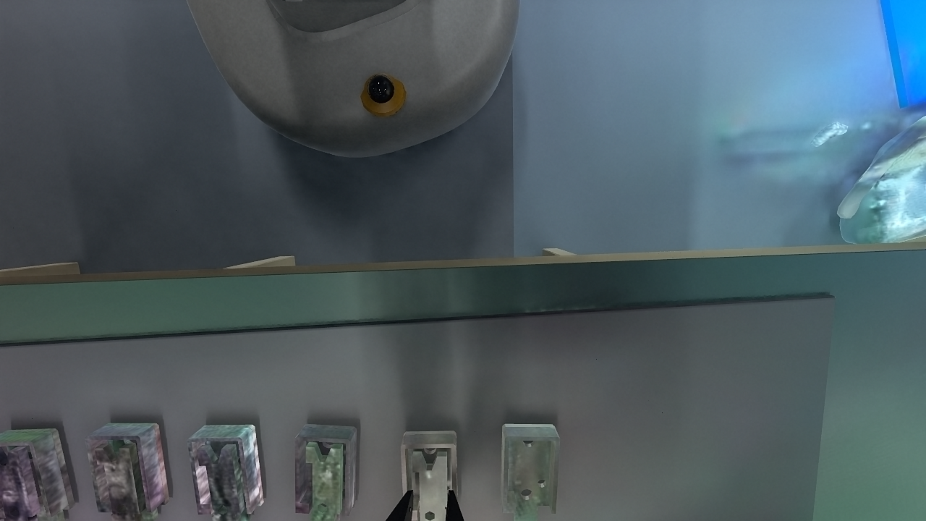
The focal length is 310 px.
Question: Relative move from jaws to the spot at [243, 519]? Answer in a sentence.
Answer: Go 7.0 cm to the left, 1.3 cm down and 0.6 cm forward.

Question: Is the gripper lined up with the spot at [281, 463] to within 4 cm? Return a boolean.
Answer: false

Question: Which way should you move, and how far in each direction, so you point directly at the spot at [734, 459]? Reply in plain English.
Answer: 10.9 cm to the right and 0.9 cm up, then it's aligned.

